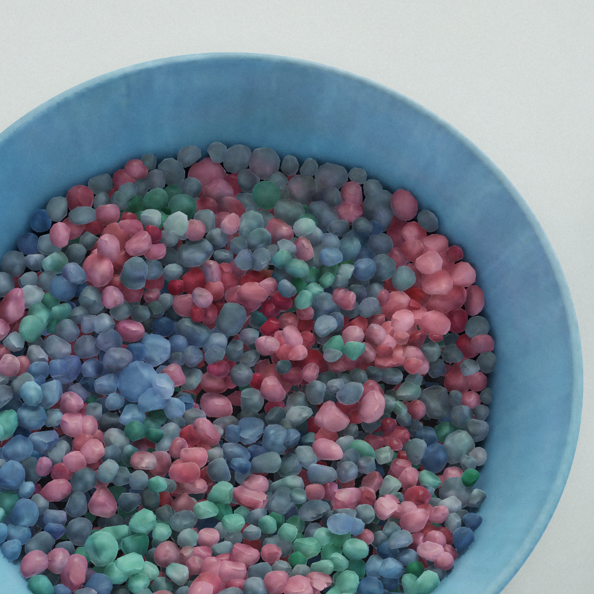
Query: Which is at a greater distance from the camera, pixel (406, 35) or pixel (17, 288)?
(A) pixel (406, 35) (B) pixel (17, 288)
Result: (A)
Query: At what distance from the camera does pixel (241, 550) appear?
(A) 17 inches (B) 5 inches (C) 9 inches (D) 3 inches
Result: (A)
Query: Depth estimate for pixel (389, 216), please.
(A) 27 inches (B) 38 inches (C) 19 inches
Result: (C)
Query: If I drew a straight line from pixel (554, 135) to pixel (241, 550), how long would it be?
(A) 13 inches (B) 7 inches
Result: (B)
Query: is pixel (554, 135) further away than 10 inches from cam
(A) No (B) Yes
Result: (B)
Query: Depth reading at pixel (56, 2)?
(A) 11 inches (B) 5 inches (C) 43 inches (D) 22 inches
Result: (D)
Query: I'd like to know the distance between pixel (389, 216) and pixel (56, 2).
(A) 9 inches (B) 6 inches
Result: (B)
